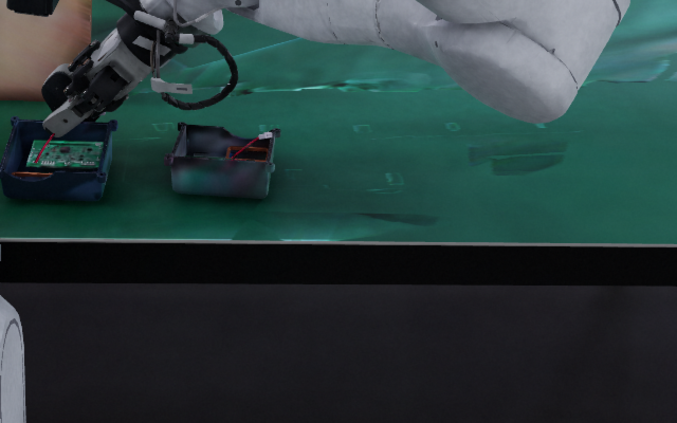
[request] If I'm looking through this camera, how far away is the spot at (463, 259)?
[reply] That's 1.02 meters.
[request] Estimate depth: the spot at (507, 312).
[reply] I'd estimate 2.27 meters.
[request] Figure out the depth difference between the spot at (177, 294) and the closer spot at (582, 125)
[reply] The spot at (177, 294) is farther by 1.03 meters.
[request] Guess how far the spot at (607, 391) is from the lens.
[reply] About 2.08 meters.
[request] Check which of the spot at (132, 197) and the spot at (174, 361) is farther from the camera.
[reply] The more distant is the spot at (174, 361).
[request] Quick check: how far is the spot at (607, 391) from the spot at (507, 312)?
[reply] Roughly 0.27 meters in a straight line.
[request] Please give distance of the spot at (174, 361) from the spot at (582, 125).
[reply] Estimated: 1.09 meters.
